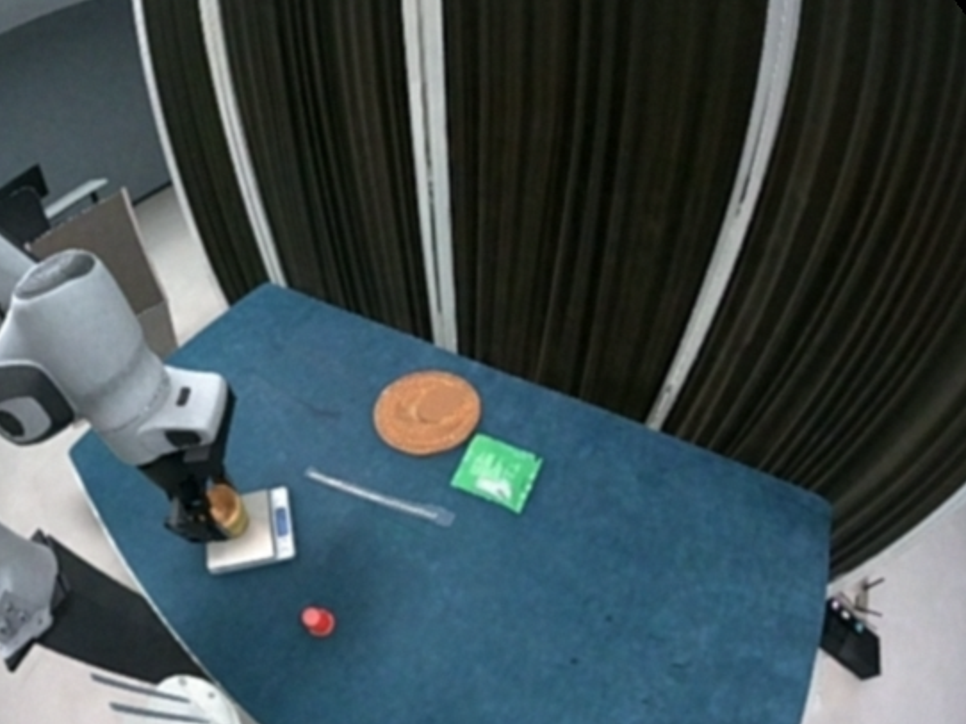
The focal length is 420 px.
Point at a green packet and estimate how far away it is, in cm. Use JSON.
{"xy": [496, 477], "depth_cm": 52.5}
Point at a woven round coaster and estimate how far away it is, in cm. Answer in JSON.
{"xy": [425, 411], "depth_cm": 60.4}
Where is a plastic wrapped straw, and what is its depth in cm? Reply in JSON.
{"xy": [432, 510], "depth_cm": 49.2}
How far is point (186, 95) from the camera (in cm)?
71.2
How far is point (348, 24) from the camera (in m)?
0.454
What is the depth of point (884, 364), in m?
0.345
